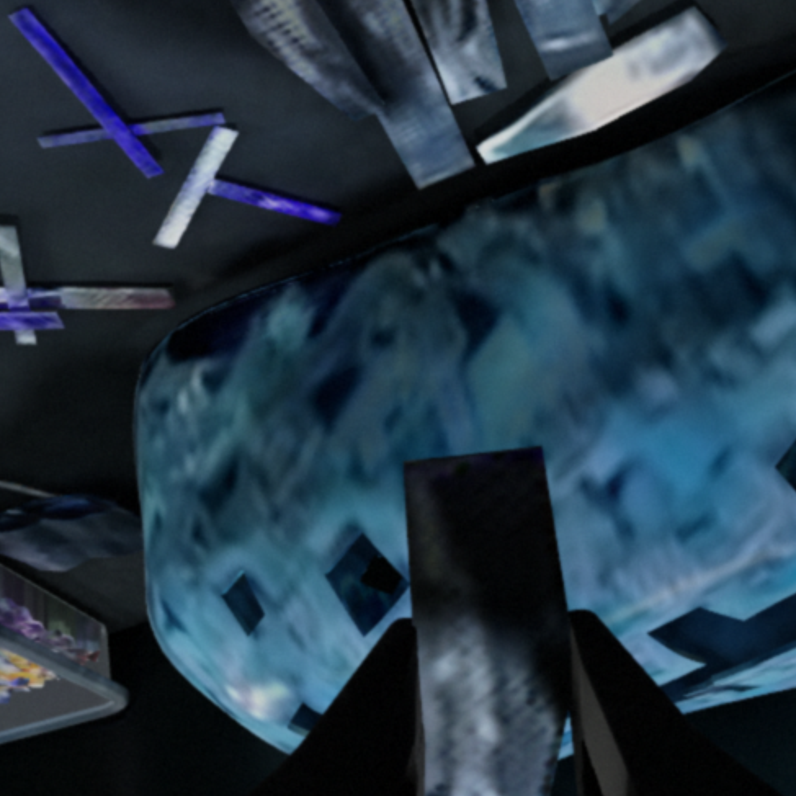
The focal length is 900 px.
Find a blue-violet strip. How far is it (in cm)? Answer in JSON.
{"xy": [87, 90], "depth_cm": 18.2}
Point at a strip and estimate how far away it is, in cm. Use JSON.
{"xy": [512, 633], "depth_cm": 10.5}
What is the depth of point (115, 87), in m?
0.187
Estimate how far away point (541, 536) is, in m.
0.101
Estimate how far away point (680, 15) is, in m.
0.191
